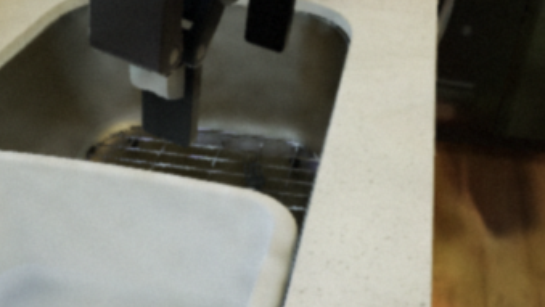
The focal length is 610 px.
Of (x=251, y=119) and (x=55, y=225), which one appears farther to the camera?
(x=251, y=119)

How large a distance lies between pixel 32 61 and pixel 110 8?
2.285 feet

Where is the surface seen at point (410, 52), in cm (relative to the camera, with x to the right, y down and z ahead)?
(15.9, -11.6, 70.8)

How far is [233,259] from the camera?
2.017 feet

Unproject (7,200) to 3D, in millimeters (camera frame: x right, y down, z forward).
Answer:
(-281, 50, 646)

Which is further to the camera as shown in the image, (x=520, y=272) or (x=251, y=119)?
(x=520, y=272)

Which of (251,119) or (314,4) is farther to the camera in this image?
(251,119)

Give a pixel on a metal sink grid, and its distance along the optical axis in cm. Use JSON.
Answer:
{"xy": [132, 142], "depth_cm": 94.3}

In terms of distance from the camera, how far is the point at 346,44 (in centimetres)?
79.0

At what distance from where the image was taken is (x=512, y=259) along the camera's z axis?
1668 millimetres

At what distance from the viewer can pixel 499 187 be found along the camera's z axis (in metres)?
1.909

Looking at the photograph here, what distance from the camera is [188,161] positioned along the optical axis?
3.078 ft

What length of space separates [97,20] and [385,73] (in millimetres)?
516

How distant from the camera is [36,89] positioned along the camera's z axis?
826mm

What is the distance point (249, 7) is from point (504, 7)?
1586 millimetres

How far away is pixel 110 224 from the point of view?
634 mm

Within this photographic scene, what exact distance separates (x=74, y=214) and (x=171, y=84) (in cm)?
46.8

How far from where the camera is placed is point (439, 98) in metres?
1.919
